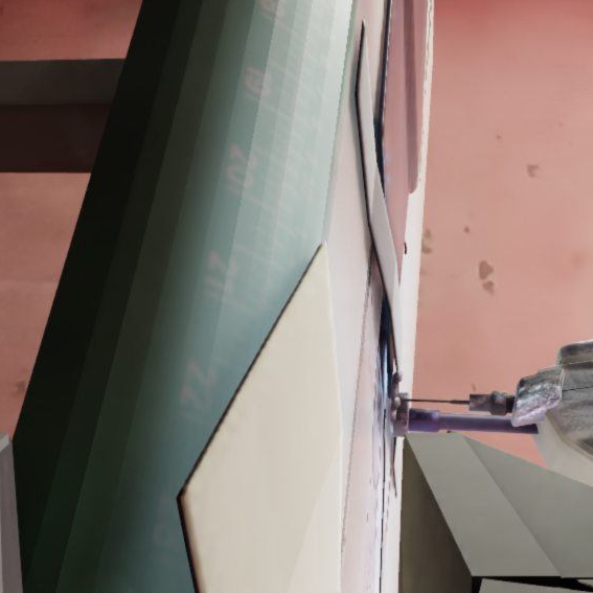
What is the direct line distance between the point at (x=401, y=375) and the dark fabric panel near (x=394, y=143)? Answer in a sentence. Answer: The actual distance between the point at (x=401, y=375) and the dark fabric panel near (x=394, y=143) is close to 3.5 in.
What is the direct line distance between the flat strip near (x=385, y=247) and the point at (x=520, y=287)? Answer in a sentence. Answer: The actual distance between the flat strip near (x=385, y=247) and the point at (x=520, y=287) is close to 29.3 in.
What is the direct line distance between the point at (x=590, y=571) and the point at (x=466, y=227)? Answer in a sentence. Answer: The actual distance between the point at (x=590, y=571) and the point at (x=466, y=227) is close to 40.5 in.
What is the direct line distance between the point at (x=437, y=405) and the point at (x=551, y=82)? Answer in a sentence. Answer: The actual distance between the point at (x=437, y=405) and the point at (x=551, y=82) is close to 19.3 in.
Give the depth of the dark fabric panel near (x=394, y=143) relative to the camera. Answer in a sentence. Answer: The dark fabric panel near (x=394, y=143) has a depth from the camera of 14.0 in.
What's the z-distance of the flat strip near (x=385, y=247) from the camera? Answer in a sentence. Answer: The flat strip near (x=385, y=247) is at a depth of 11.9 in.
